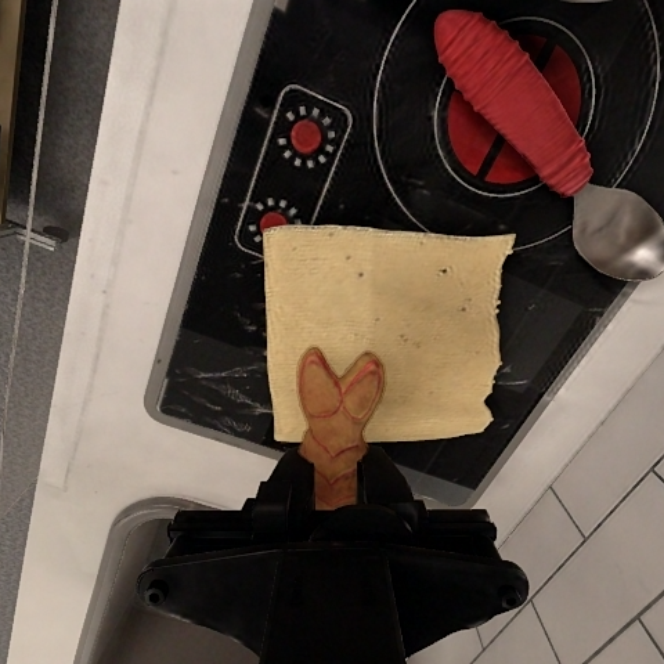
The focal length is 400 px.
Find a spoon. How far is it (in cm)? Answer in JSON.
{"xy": [634, 244], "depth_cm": 17.3}
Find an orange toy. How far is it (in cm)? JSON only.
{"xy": [324, 414], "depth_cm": 14.8}
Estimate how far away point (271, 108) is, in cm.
15.5
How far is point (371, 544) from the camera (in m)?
0.105
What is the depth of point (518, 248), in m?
0.177
